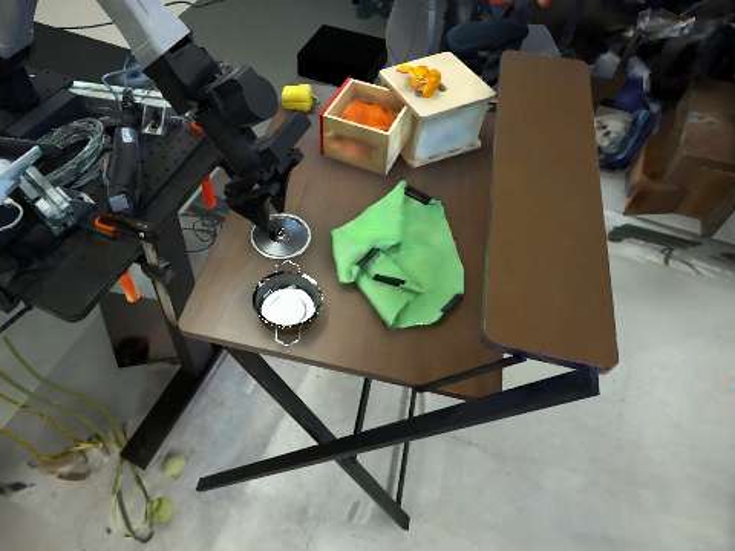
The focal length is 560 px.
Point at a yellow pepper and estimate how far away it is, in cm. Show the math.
Position in the image: (294, 98)
Edges: (281, 97), (320, 97)
Apparent size = 320 - 281 = 39 px
Actual size ≈ 7.4 cm
Distance from the camera = focal length * actual size / apparent size = 560 * 7.4 / 39 = 106.3 cm
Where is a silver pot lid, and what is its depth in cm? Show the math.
Position in the image: (297, 231)
Edges: (249, 236), (310, 236)
Apparent size = 310 - 249 = 61 px
Actual size ≈ 9.7 cm
Distance from the camera = focal length * actual size / apparent size = 560 * 9.7 / 61 = 89.0 cm
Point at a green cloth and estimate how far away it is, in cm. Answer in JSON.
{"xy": [423, 273], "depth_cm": 84.8}
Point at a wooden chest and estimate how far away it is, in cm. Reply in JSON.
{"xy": [441, 123], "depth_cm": 95.6}
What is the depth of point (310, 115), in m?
1.095
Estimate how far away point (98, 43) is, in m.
1.216
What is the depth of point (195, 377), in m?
1.469
